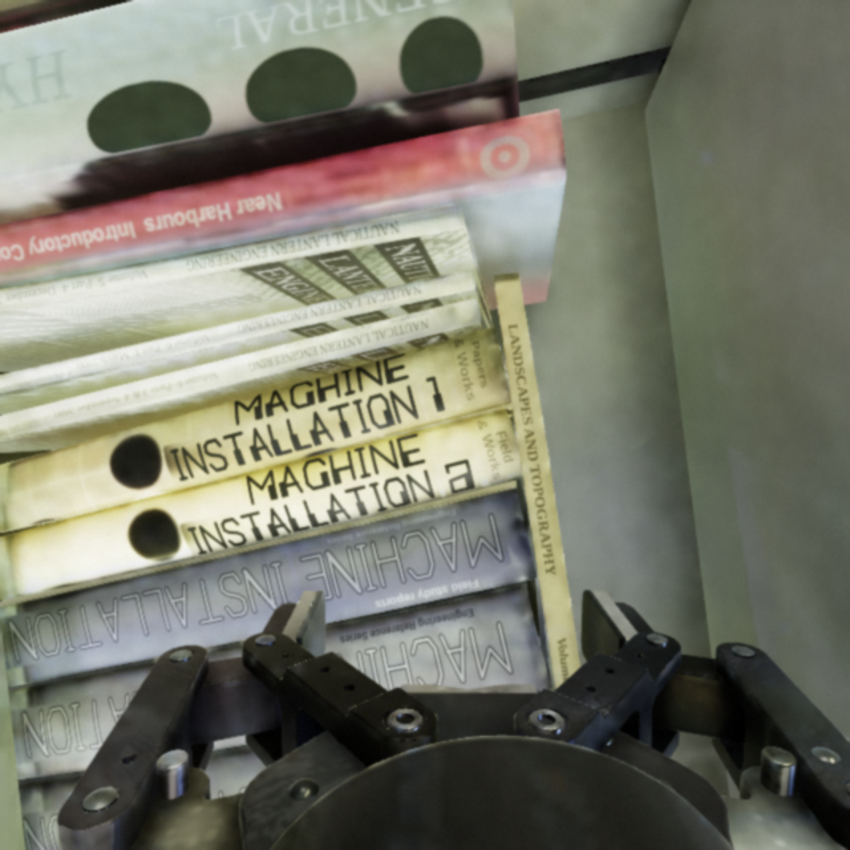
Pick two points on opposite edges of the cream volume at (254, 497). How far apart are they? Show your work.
Real size ≈ 2.9 cm
Opposite edges: (248, 473), (265, 541)
Apparent size = sqrt((265 - 248)^2 + (541 - 473)^2) = 70 px
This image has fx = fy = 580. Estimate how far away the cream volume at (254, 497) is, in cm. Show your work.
Distance = focal length * real size / apparent size = 580 * 2.9 / 70 = 24.0 cm
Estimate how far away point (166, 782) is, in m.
0.104
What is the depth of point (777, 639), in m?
0.256
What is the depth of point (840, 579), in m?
0.197
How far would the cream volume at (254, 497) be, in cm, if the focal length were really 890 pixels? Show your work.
Distance = focal length * real size / apparent size = 890 * 2.9 / 70 = 36.9 cm
